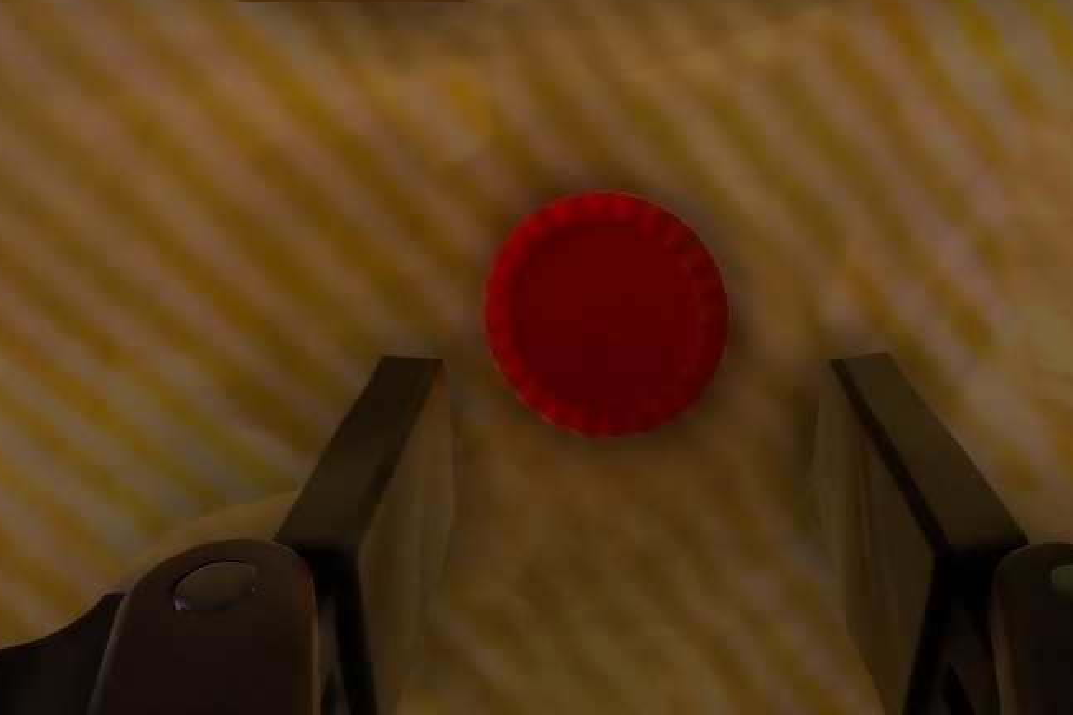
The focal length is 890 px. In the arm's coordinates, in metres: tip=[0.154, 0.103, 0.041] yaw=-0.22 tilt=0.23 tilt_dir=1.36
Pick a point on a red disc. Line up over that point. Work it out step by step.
Red disc: at (623, 294)
Where the gripper would land: (631, 391)
Gap right in the picture ~ -0.001 m
Gap up in the picture ~ 0.013 m
Picture right, in the arm's axes = (cos(yaw), sin(yaw)) = (cos(-0.22), sin(-0.22)) = (0.976, -0.218)
Picture up, in the arm's axes = (-sin(yaw), cos(yaw)) = (0.218, 0.976)
Move = gap right * picture right + gap up * picture up = -0.001 * (0.976, -0.218) + 0.013 * (0.218, 0.976) = (0.002, 0.013) m
Goal = tip + move = (0.154, 0.103) + (0.002, 0.013) = (0.156, 0.116) m
Distance to move = sqrt(0.002**2 + 0.013**2) = 0.013 m
Lined up before the move (within 0.02 m)? 0.013 < 0.02, so yes
